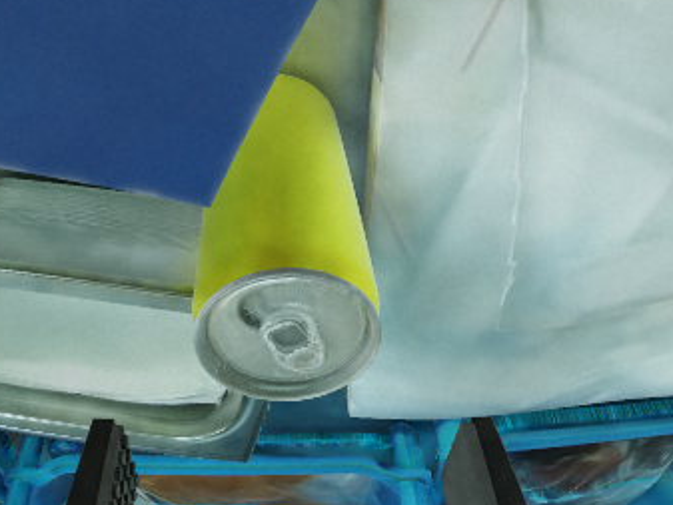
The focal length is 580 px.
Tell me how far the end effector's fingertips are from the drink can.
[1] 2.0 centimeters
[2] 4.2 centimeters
[2]
